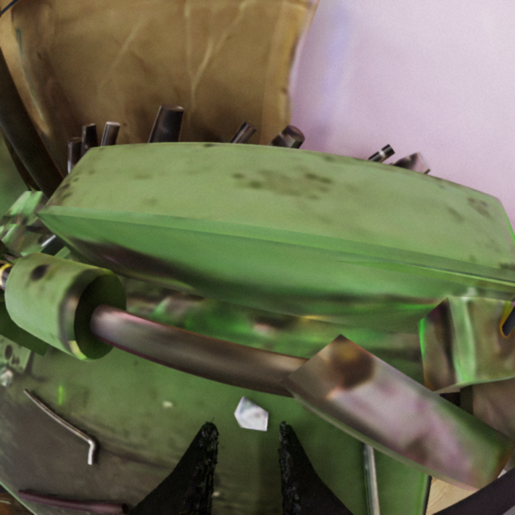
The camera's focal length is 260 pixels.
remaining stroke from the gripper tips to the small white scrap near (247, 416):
2.0 cm
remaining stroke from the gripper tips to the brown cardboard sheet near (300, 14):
9.0 cm
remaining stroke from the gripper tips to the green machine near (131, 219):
1.4 cm
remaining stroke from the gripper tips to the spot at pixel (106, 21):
9.6 cm
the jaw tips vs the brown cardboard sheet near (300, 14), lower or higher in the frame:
lower
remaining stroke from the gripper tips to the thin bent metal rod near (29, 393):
0.7 cm
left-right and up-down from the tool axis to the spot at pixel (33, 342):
left: 14.2 cm; up: 1.2 cm
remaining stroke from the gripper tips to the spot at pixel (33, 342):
2.6 cm
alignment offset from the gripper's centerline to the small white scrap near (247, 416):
left: 0.1 cm; down: 1.9 cm
